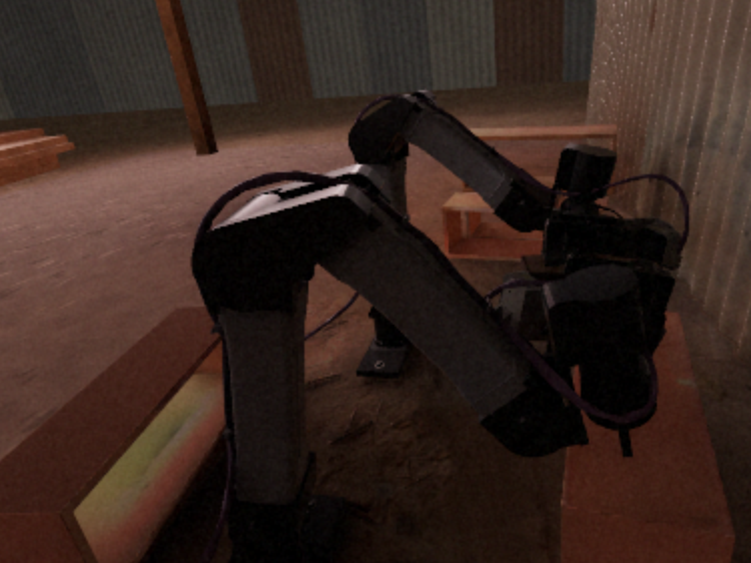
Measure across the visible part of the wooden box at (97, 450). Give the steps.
Actual size ≈ 17.5 cm
Opposite edges: (61, 408), (162, 525)
Apparent size = √((162 − 61)² + (525 − 408)²) = 155 px
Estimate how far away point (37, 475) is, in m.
0.483
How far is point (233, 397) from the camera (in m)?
0.405
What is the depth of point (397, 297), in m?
0.362
